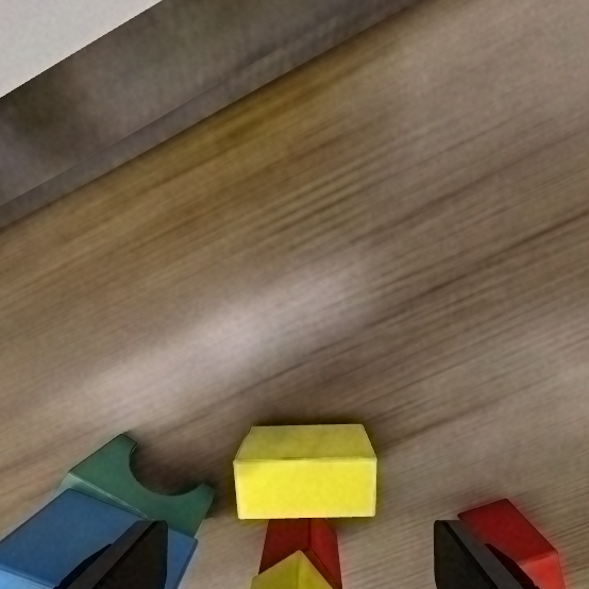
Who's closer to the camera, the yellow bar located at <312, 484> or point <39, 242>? The yellow bar located at <312, 484> is in front.
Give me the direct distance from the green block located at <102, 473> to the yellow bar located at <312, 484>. That's roughly 0.095 meters.
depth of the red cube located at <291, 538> 0.094 meters or so.
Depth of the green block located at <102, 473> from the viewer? Depth: 0.100 meters.
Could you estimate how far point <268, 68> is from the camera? Depth: 0.128 meters.
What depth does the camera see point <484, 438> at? Estimated at 0.108 meters.
